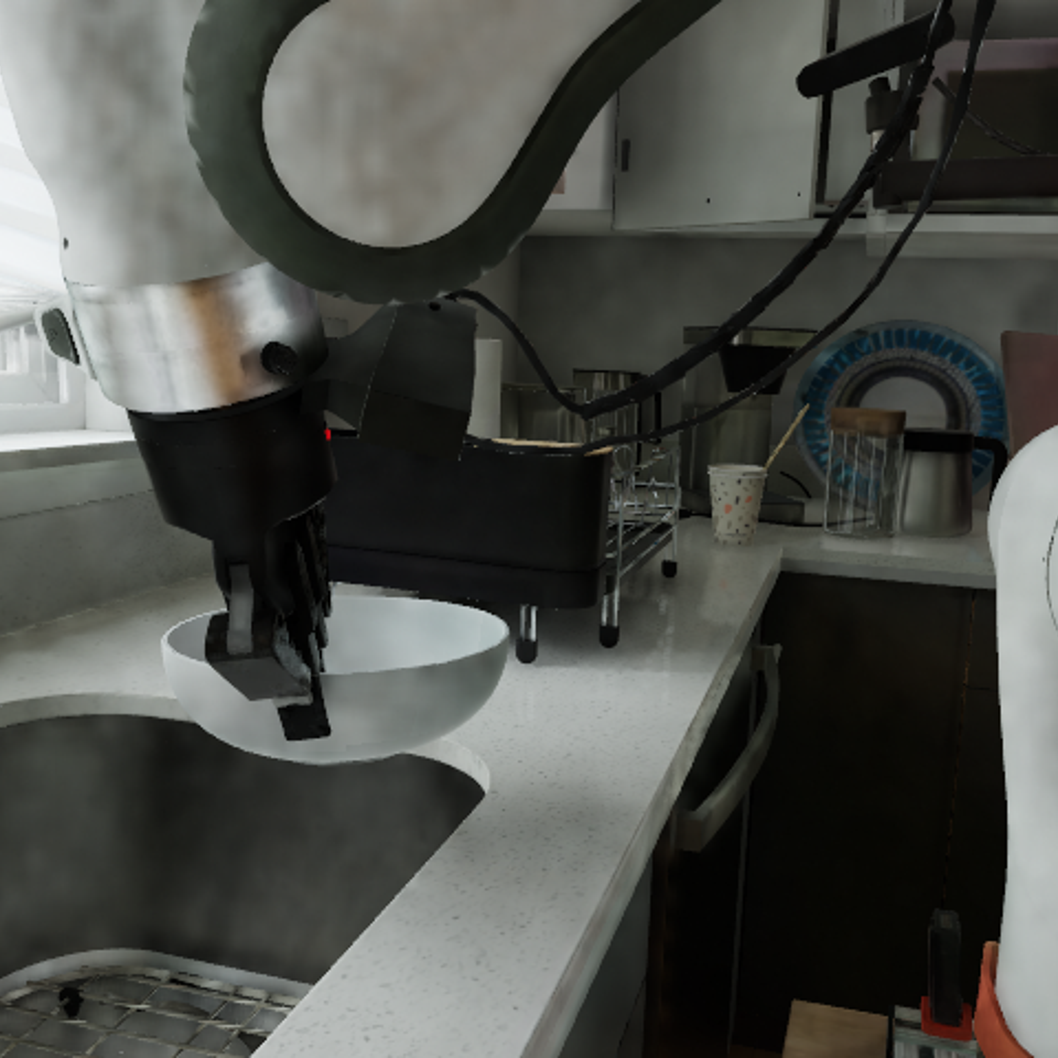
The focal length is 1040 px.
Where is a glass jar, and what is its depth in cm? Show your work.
Pixel: (869, 444)
Opposite edges: (858, 539), (869, 408)
Size in the image = √((869 − 858)² + (539 − 408)²) = 131 px
Actual size ≈ 20.7 cm
Depth = focal length × actual size ÷ size in the image = 1040 × 20.7 ÷ 131 = 164.3 cm
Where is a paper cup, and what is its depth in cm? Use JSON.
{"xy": [737, 519], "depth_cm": 153.4}
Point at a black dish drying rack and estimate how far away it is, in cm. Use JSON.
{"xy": [452, 580], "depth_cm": 91.5}
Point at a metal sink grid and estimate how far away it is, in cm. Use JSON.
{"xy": [190, 981], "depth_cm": 79.7}
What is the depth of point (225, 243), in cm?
36.0
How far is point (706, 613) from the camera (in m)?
1.129
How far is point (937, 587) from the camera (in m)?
1.561
